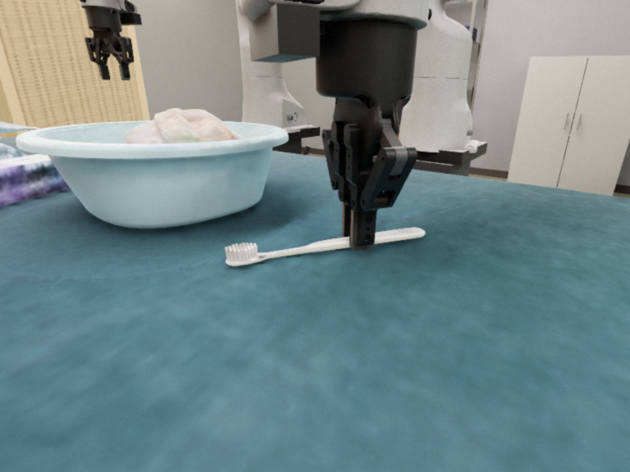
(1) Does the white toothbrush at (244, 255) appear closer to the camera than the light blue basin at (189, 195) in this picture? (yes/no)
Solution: Yes
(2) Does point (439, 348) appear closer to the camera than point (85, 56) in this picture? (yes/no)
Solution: Yes
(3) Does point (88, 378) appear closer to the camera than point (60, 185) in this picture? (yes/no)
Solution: Yes
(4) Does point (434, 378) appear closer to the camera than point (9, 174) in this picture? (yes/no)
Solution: Yes
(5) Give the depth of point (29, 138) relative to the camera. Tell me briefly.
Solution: About 33.7 cm.
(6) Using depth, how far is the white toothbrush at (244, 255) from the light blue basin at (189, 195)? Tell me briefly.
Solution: Around 10.5 cm, point to point.
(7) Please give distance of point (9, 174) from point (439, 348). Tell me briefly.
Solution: It's about 50.4 cm.
